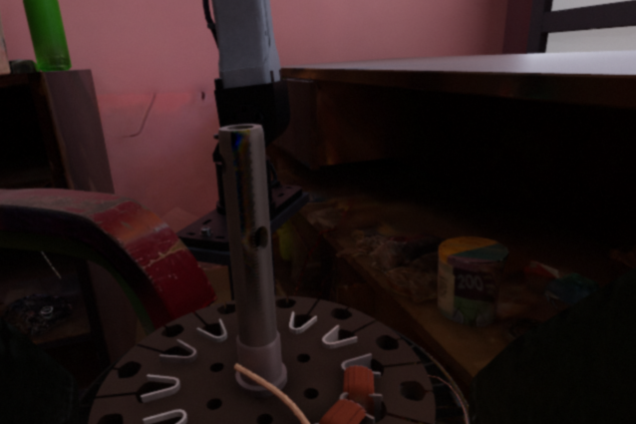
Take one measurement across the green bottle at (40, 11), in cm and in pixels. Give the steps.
Actual size ≈ 7.3 cm
Edges: (26, 15), (59, 7)
Apparent size = √((59 - 26)² + (15 - 7)²) = 34 px
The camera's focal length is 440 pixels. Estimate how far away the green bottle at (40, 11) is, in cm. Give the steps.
Distance = focal length × actual size / apparent size = 440 × 7.3 / 34 = 94.5 cm
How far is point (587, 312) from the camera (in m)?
0.060
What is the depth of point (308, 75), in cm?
92.3
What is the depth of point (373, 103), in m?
0.953
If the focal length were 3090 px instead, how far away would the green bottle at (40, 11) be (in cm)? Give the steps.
Distance = focal length × actual size / apparent size = 3090 × 7.3 / 34 = 663.4 cm
